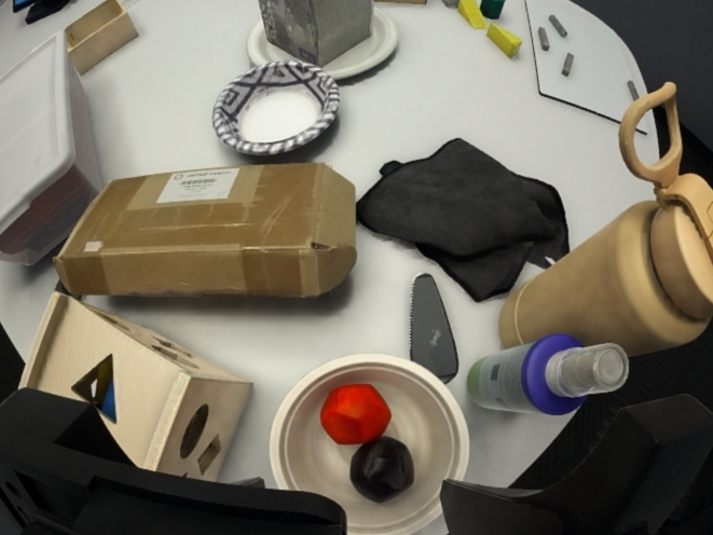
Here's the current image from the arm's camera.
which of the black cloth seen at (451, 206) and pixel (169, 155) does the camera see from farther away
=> Pixel (169, 155).
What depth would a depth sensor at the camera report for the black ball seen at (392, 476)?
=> 26cm.
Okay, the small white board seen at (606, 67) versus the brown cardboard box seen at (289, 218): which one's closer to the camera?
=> The brown cardboard box.
